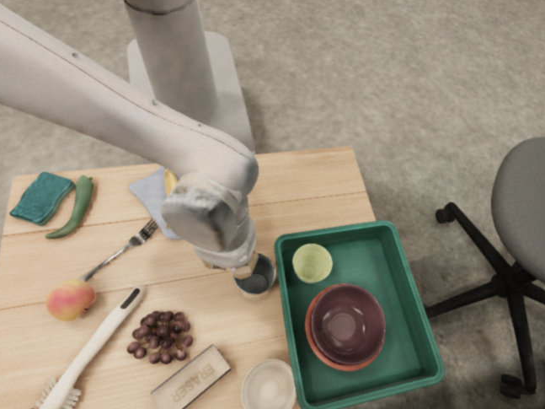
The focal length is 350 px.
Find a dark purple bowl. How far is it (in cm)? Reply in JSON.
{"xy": [347, 319], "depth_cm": 71.7}
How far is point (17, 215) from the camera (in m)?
0.71
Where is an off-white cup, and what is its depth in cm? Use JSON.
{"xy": [266, 385], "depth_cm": 65.3}
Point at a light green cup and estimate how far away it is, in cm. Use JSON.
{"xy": [310, 260], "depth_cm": 77.3}
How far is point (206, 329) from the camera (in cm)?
68.5
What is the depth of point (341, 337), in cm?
69.9
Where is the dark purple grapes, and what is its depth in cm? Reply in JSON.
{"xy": [155, 341], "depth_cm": 63.0}
